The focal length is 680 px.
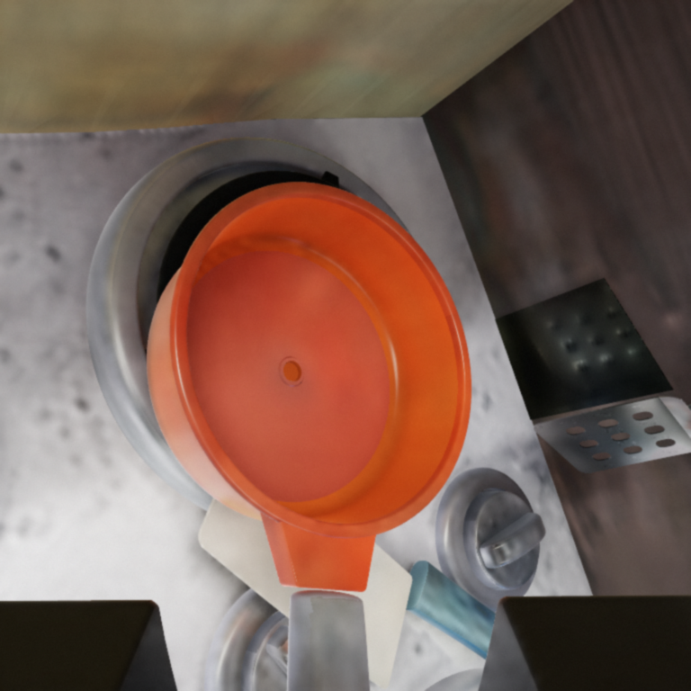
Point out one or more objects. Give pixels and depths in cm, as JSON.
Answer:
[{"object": "stove knob", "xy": [489, 530], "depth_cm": 25.2}, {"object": "orange pot", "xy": [360, 353], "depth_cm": 20.6}, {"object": "perforated kitchen utensil", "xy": [562, 441], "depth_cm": 21.3}]

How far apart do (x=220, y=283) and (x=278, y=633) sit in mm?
100

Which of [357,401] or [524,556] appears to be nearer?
[357,401]

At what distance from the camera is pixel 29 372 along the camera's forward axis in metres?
0.18

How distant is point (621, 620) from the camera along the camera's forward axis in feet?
0.16

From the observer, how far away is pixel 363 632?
0.15 m

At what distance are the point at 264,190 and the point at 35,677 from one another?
0.14m

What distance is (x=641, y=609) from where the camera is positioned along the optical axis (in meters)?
0.05

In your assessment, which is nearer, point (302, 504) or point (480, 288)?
point (302, 504)

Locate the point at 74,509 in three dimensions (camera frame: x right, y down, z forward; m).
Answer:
(-0.073, 0.044, 0.183)

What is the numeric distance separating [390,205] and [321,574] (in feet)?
0.56

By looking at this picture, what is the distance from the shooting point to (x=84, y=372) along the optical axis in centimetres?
19.3

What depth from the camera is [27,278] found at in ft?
0.62

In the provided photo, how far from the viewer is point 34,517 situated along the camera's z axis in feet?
0.58

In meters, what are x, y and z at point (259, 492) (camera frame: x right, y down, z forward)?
(-0.019, 0.032, 0.146)

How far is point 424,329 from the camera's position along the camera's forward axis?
205 mm

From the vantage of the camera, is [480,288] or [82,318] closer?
[82,318]

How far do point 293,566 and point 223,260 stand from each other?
84 mm
